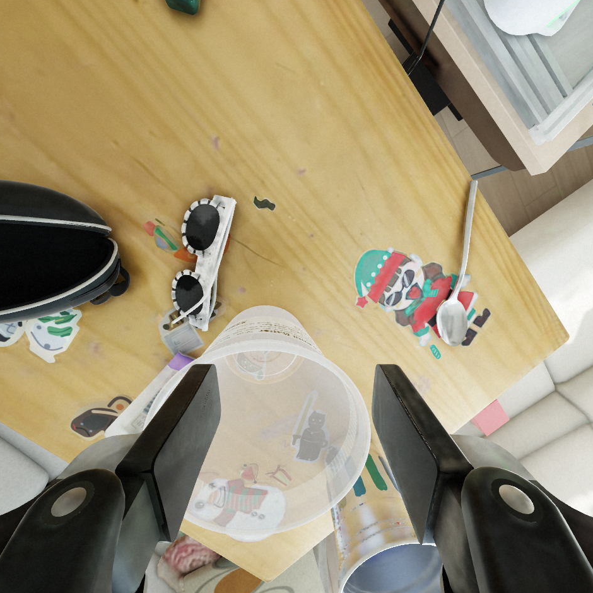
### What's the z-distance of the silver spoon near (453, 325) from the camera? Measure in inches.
10.8 inches

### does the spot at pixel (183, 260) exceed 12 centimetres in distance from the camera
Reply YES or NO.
YES

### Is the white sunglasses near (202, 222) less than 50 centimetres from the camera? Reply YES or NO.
YES

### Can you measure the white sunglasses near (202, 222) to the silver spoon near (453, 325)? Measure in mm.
274 millimetres

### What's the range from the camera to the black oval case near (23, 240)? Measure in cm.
21.5 centimetres

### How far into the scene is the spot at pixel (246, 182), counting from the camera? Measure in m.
0.230 metres

